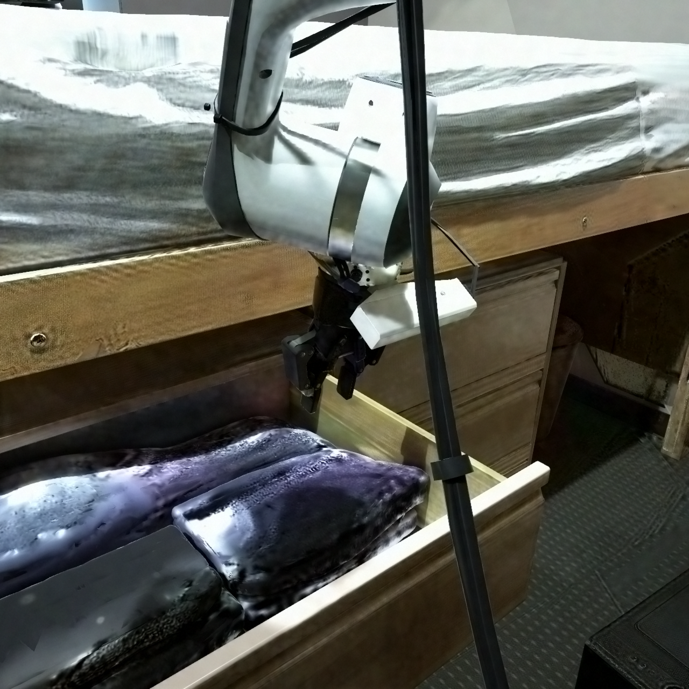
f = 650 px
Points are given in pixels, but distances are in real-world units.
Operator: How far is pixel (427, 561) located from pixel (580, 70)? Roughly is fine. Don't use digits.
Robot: ninety-three centimetres
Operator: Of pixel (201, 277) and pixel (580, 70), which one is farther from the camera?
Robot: pixel (580, 70)
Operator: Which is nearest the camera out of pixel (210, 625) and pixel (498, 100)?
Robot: pixel (210, 625)
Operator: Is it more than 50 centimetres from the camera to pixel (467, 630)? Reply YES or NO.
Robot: YES
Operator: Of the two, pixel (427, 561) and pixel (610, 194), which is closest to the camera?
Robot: pixel (427, 561)
